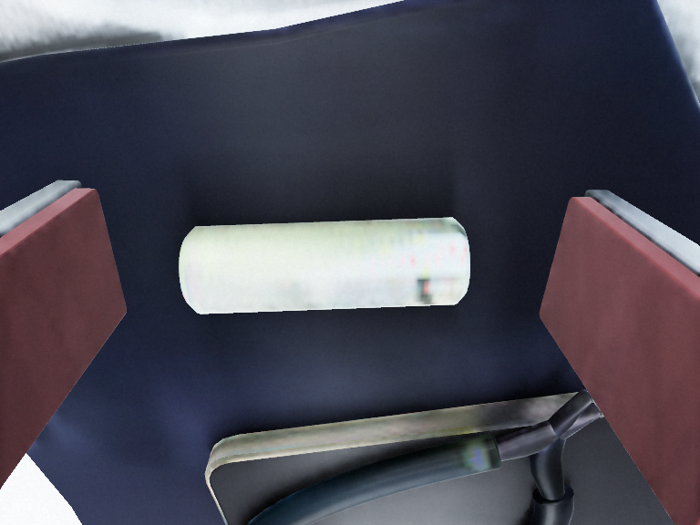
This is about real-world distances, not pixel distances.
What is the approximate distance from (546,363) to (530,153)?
2.66 inches

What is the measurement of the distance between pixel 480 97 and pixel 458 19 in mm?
17

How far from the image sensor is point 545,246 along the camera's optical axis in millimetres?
123

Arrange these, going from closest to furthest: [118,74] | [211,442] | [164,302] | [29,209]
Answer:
[29,209]
[118,74]
[164,302]
[211,442]

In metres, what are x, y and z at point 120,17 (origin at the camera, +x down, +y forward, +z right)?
(-0.053, 0.100, -0.050)

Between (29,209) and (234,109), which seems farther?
(234,109)

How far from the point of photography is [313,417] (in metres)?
0.151

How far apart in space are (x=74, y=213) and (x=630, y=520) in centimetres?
19.6

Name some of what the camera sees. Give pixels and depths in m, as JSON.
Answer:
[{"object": "pale green cylinder", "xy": [396, 268], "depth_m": 0.101}, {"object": "dark handled pliers", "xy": [441, 459], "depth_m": 0.135}]

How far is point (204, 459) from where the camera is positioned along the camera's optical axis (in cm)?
15.9

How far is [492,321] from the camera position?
13.4cm

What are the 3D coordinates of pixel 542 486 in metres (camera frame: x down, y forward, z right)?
(0.070, 0.144, 0.060)

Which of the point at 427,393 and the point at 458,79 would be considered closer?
the point at 458,79

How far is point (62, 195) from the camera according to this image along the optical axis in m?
0.067

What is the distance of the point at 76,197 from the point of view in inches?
2.65

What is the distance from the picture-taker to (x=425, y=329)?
13.5 cm

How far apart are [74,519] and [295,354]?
0.416ft

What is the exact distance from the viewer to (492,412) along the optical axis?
143mm
